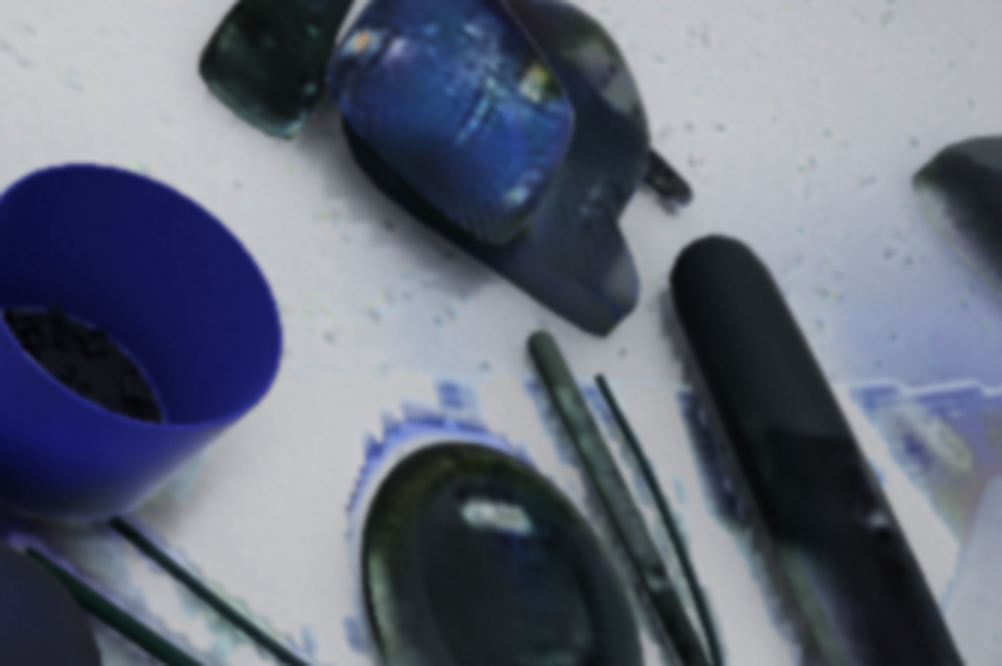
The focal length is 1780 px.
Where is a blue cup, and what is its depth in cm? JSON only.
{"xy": [105, 325], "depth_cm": 40.2}
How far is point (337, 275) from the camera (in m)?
0.461
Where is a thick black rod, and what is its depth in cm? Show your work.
Location: (878, 610)
Edges: (793, 593), (906, 541)
Span in the image = √((906 − 793)² + (593 − 541)²) = 124 px
True span ≈ 3.3 cm
Distance = focal length × true span ÷ span in the image = 1780 × 3.3 ÷ 124 = 47.4 cm
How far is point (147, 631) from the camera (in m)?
0.359
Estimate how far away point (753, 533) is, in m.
0.489
